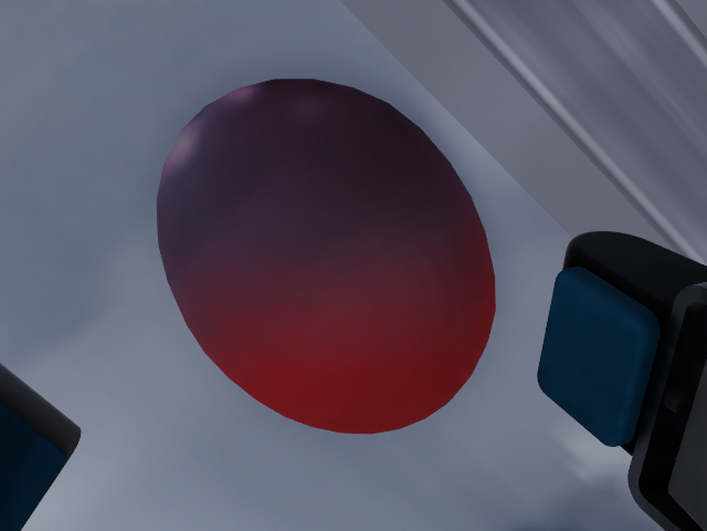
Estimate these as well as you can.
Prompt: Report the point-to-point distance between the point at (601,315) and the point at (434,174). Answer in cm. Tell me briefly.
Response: The distance of the point at (601,315) from the point at (434,174) is about 4.1 cm.

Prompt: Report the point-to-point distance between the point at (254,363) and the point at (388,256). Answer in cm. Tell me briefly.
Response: The distance of the point at (254,363) from the point at (388,256) is about 3.3 cm.

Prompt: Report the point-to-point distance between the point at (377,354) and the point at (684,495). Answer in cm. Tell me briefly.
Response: The distance of the point at (377,354) from the point at (684,495) is about 5.6 cm.

